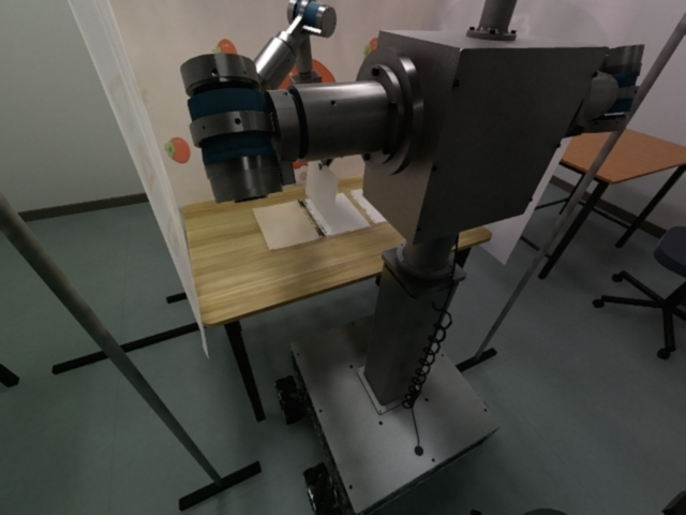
Query: How far from the camera would you say the white refill sheet near (324, 188) is?
Result: The distance from the camera to the white refill sheet near (324, 188) is 1033 millimeters.
Query: Tell me how far into the scene the beige notebook cover near (282, 227) sits, measured from the camera.
Result: Relative to the camera, the beige notebook cover near (282, 227) sits at a depth of 1074 millimeters.
Query: the surface at (602, 447) vs the surface at (302, 55), which is further away
Result: For the surface at (602, 447) versus the surface at (302, 55), the deeper object is the surface at (602, 447).
Query: Camera-to-surface at (146, 312) range?
Result: In camera coordinates, the surface at (146, 312) has a depth of 1680 millimeters.
